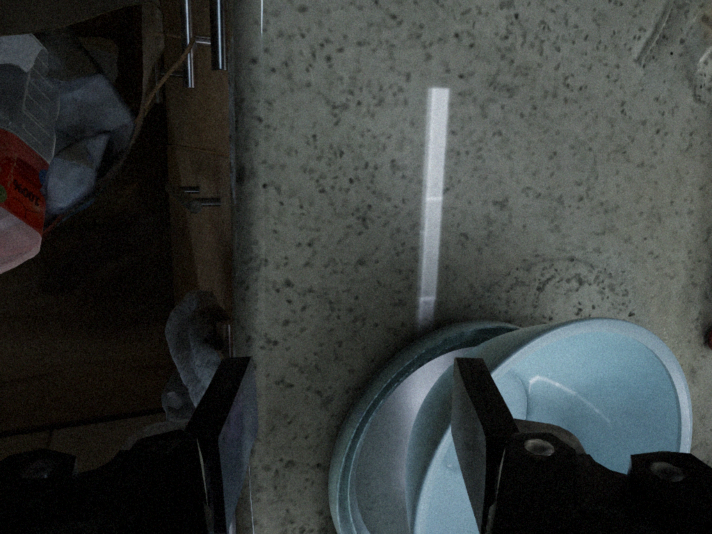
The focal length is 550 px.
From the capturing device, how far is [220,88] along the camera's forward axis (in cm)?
47.7

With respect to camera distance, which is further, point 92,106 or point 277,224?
point 92,106

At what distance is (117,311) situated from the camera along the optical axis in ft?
3.502

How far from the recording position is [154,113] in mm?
1020

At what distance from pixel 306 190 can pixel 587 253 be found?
0.203 m

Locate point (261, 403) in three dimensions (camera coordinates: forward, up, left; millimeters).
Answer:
(302, -75, 51)

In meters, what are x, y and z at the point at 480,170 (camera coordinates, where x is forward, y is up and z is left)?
(0.325, 0.057, -0.073)

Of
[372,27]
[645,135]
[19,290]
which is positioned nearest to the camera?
[372,27]

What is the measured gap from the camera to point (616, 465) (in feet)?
1.158

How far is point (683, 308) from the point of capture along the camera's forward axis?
42.5 centimetres

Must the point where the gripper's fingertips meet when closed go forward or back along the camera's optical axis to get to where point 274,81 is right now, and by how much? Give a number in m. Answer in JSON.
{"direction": "forward", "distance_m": 0.126}

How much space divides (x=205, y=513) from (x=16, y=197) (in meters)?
0.527

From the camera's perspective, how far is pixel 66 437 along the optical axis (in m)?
0.953

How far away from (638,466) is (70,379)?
3.783 feet

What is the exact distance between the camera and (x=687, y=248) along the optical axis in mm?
412

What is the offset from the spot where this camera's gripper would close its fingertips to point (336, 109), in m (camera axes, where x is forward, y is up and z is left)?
(0.141, 0.111, 0.009)

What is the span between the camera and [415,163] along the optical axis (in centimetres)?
30.7

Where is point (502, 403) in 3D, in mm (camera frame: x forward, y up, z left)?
(114, -28, -30)

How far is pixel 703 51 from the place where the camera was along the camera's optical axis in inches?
14.80

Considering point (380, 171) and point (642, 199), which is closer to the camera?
point (380, 171)

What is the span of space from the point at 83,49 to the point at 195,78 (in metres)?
0.265

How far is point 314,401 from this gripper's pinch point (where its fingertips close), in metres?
0.179

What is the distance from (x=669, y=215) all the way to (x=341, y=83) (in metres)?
0.266

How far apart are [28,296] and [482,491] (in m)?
1.088

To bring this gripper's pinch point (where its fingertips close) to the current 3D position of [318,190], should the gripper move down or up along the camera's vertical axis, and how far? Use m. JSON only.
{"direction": "up", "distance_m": 0.070}

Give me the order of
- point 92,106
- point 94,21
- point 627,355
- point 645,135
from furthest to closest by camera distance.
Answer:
point 94,21 > point 92,106 > point 645,135 > point 627,355
